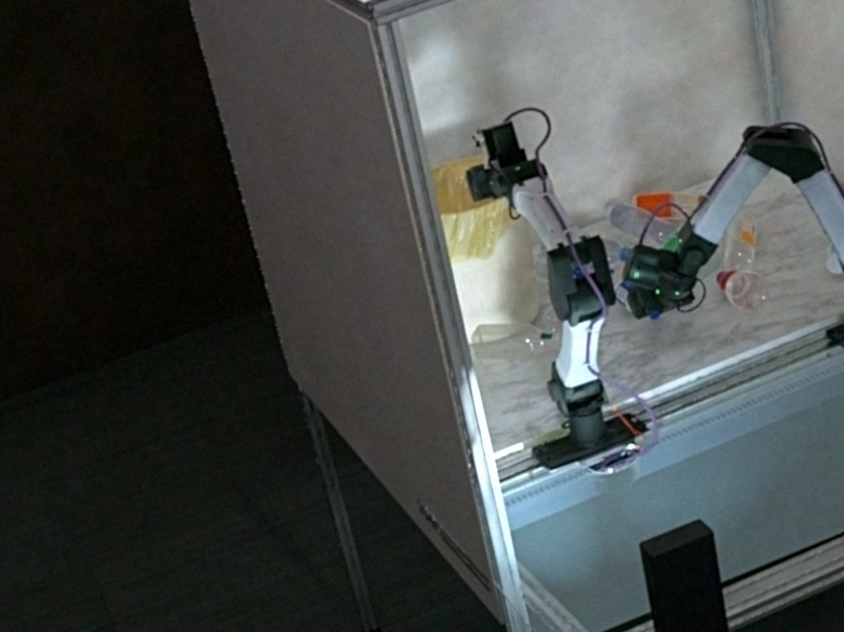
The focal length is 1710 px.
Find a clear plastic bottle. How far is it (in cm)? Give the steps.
Pixel: (493, 344)
Opposite edges: (472, 341), (558, 341)
Apparent span = 558 − 472 = 86 px
True span ≈ 17.0 cm
Depth = focal length × true span ÷ apparent span = 1710 × 17.0 ÷ 86 = 338.0 cm
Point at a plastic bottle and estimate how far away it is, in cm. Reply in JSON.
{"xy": [740, 291], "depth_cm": 326.2}
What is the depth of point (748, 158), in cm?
300.5
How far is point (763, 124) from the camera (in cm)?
387.3
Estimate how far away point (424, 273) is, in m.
2.501
